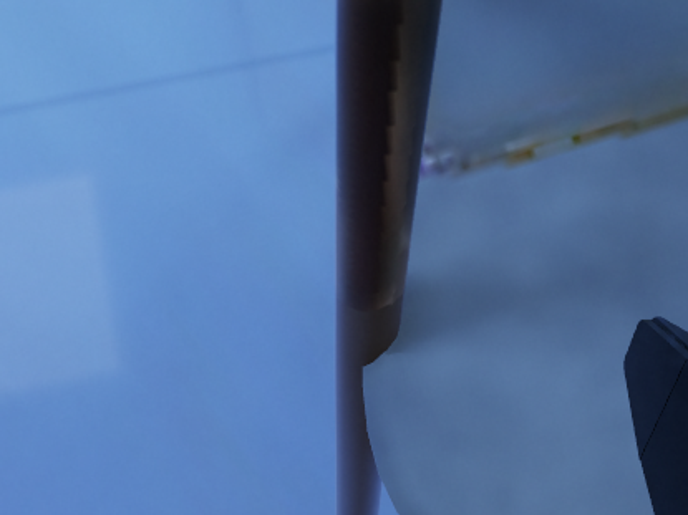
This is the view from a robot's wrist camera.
How far does the camera sit from point (425, 484)? -> About 0.453 metres
Report the point-to-point distance between point (438, 370) and point (425, 484). -> About 0.047 metres
Report the depth value at point (511, 500). -> About 0.447 metres
I'm trying to tell which is farther from the camera, point (375, 245) or point (438, 370). -> Point (438, 370)
